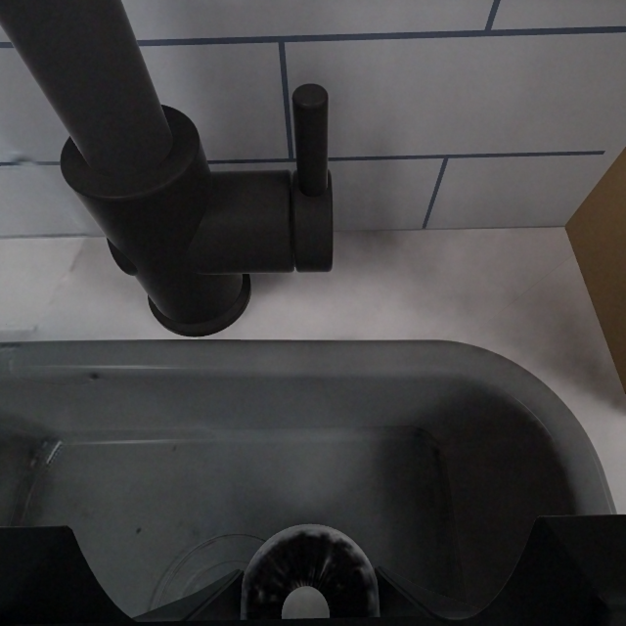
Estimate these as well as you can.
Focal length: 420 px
farther one between the tap lever @ column 308, row 111 and the point at column 301, row 78 - The point at column 301, row 78.
the point at column 172, row 438–the point at column 301, row 78 distance - 6.2 inches.
which farther the point at column 331, row 445 vs the point at column 217, row 360 - The point at column 331, row 445.
estimated 3D distance, the tap lever @ column 308, row 111 to the point at column 217, row 360 - 3.2 inches.
the point at column 134, row 249 distance to camera - 4.2 inches.
range the point at column 201, row 572 to the point at column 331, row 445 - 2.8 inches.
3D distance between the point at column 610, row 324 and the point at column 134, row 249 - 5.9 inches.
camera depth of the point at column 172, row 438 - 7.6 inches.
